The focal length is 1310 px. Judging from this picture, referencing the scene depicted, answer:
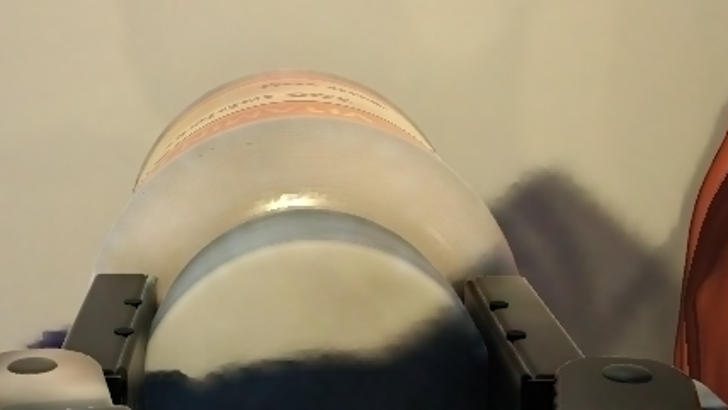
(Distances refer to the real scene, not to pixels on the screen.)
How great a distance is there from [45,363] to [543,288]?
19.8cm

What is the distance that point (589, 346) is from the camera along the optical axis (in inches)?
11.82

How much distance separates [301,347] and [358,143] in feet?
0.103

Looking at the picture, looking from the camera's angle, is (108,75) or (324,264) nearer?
(324,264)

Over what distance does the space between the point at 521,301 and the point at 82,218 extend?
0.514 feet

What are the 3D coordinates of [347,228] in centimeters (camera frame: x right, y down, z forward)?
(-0.2, 0.3, 14.3)

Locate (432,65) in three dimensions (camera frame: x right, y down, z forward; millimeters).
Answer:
(15, -30, 282)

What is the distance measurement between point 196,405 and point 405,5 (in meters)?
0.156

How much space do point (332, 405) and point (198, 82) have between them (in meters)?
0.150

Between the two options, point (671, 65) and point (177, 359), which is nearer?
point (177, 359)

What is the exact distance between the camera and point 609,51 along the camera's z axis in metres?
0.285

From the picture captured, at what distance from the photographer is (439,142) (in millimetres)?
286

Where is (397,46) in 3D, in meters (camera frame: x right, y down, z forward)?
(0.007, -0.034, 0.280)

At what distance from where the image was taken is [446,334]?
0.454ft

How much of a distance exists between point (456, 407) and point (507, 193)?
0.503 feet

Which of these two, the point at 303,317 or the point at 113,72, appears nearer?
the point at 303,317

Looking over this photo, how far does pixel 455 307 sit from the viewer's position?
0.138m

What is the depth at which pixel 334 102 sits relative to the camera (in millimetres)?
185

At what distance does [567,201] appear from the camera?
0.292 m

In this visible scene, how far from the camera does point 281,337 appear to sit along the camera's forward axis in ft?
0.450

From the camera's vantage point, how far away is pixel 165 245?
15.5 centimetres
